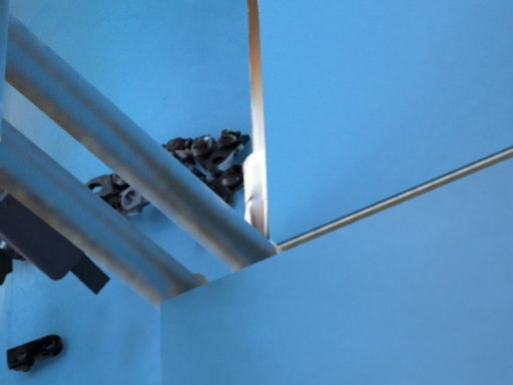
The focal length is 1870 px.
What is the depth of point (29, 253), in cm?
123.4
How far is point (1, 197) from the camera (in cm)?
120.4
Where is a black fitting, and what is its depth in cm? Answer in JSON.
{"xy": [17, 357], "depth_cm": 141.5}
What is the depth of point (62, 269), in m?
1.25
